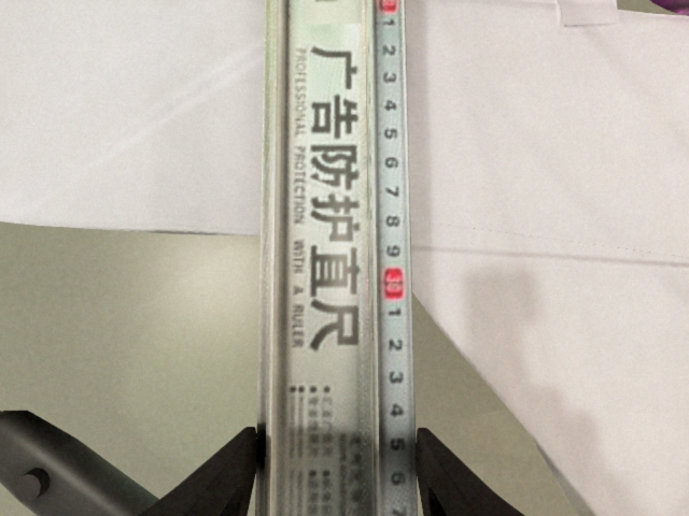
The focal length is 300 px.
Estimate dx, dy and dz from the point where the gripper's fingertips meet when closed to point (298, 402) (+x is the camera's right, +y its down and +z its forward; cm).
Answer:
(-1.2, -1.3, 0.1)

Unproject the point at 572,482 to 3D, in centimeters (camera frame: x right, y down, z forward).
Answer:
(10.8, 10.7, 14.4)

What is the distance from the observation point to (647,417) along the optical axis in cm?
14.7

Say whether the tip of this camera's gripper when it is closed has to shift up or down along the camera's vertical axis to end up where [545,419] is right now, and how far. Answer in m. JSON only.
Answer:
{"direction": "down", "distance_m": 0.020}

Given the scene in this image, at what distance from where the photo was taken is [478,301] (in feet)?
0.495

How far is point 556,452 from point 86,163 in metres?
0.272

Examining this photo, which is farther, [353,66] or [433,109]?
[433,109]

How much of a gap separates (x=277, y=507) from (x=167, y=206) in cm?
13.7

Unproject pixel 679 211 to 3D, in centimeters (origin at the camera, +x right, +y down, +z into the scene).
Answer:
(17.3, -2.4, 15.6)

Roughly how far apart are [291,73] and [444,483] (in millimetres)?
129

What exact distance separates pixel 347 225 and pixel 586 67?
6.70 inches

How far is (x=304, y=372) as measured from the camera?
9.7 cm

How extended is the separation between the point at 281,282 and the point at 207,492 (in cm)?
5.5

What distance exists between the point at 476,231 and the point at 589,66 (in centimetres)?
11.1

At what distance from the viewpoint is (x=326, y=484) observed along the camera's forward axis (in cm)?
9.4

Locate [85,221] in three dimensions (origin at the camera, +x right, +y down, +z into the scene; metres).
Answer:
(-0.130, -0.018, 0.151)

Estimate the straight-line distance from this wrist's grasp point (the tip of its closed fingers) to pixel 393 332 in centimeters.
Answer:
3.9

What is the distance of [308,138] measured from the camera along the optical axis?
0.103 meters

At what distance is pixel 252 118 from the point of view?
0.157 meters

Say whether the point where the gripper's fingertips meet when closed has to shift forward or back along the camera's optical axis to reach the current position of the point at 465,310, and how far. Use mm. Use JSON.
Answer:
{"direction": "forward", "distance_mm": 55}

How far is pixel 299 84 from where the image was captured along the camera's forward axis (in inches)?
4.13

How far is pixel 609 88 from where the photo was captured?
16.2cm

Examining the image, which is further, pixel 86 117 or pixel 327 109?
pixel 86 117

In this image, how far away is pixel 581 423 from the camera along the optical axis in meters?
0.146

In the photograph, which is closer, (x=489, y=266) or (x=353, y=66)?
(x=353, y=66)
